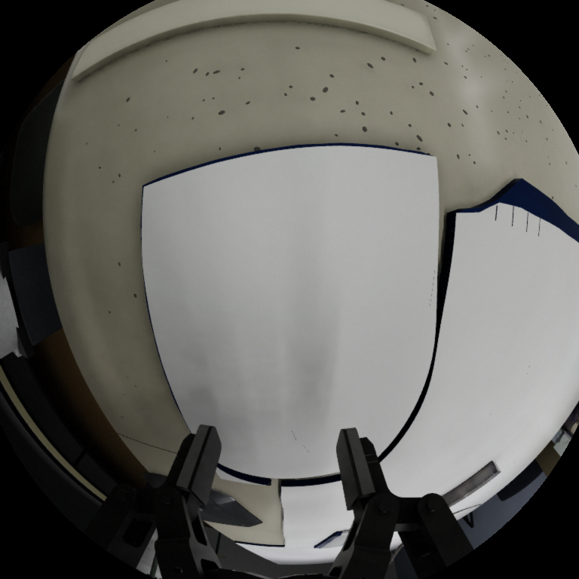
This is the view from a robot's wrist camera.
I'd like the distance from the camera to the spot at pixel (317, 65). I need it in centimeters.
approximately 8.1cm
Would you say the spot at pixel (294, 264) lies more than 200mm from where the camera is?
no
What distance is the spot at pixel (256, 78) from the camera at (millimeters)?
approximately 84mm
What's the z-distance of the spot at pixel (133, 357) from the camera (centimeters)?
approximately 14.0cm
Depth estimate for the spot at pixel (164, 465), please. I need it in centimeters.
approximately 19.6cm
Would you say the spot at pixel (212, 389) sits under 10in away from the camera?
yes
